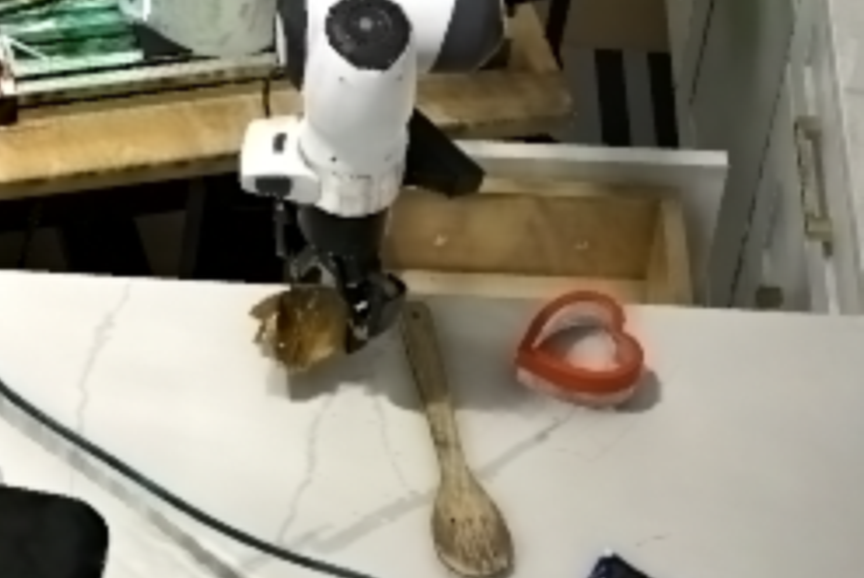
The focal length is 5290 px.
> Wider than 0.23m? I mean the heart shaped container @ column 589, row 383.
No.
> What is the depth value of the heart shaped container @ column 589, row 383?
4.37m.
